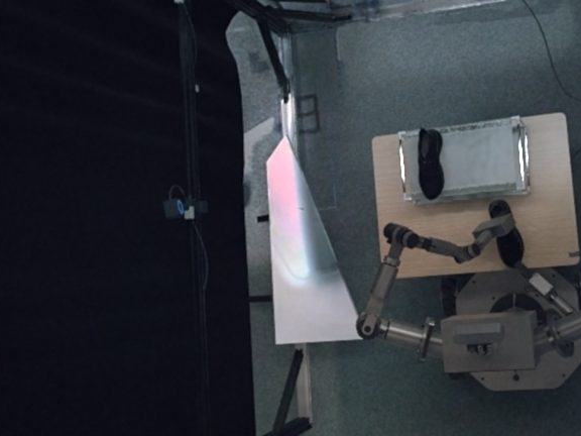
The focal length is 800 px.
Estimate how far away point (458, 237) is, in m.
3.234
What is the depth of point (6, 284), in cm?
248.2
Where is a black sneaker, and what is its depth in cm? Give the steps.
Pixel: (431, 192)
Edges: (429, 129), (432, 199)
Span in the image = sqrt((432 - 429)^2 + (199 - 129)^2) = 70 px
Actual span ≈ 26.6 cm
Depth = focal length * actual span / span in the image = 800 * 26.6 / 70 = 304.0 cm
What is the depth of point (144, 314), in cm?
317.9
